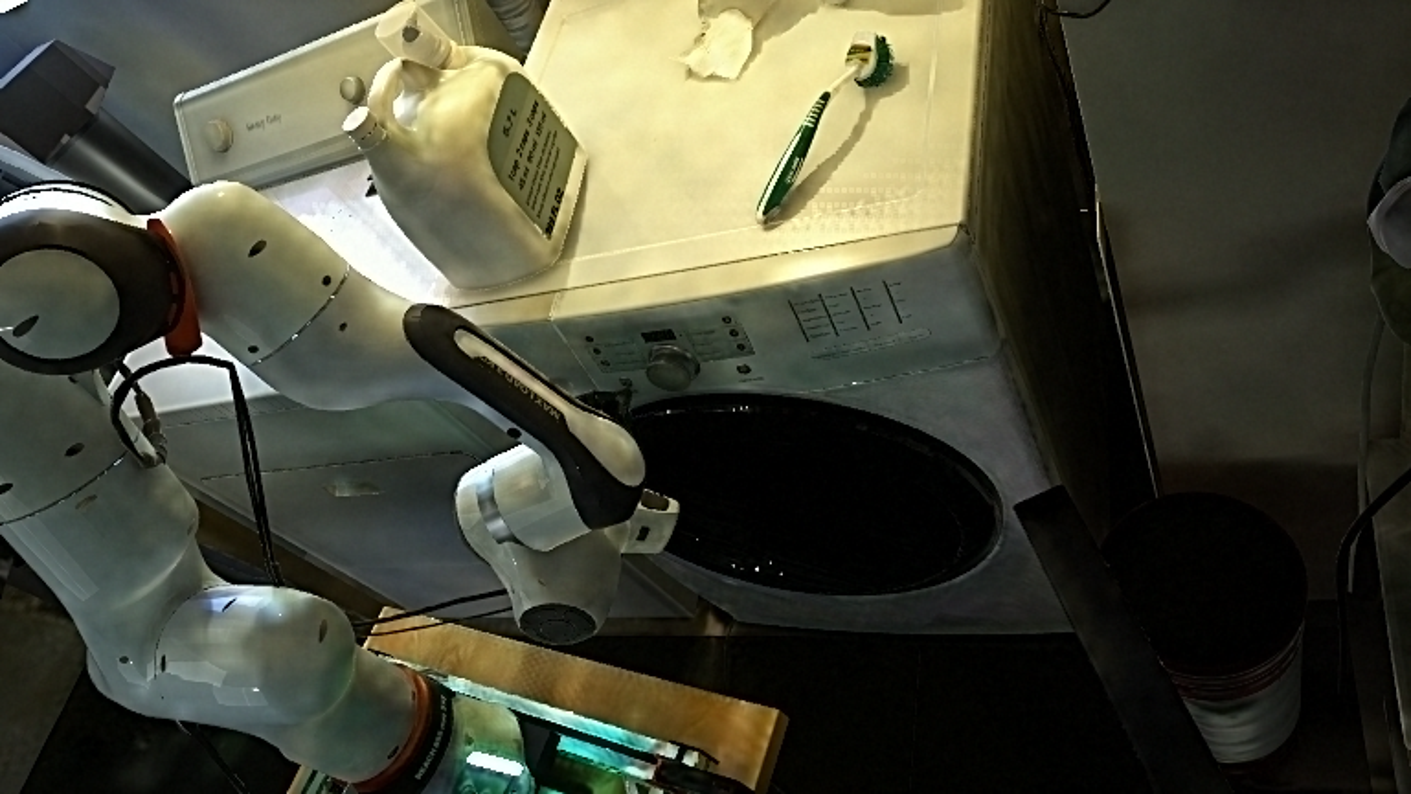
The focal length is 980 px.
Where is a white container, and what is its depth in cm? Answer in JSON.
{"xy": [495, 147], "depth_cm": 107.8}
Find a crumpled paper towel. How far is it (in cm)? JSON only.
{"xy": [737, 15], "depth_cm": 127.2}
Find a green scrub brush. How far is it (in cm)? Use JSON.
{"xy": [864, 59], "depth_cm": 105.5}
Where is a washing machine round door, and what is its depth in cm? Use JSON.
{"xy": [831, 473], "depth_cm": 116.5}
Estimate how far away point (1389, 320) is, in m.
0.710
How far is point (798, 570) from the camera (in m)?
1.443
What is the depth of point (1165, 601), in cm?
114.5
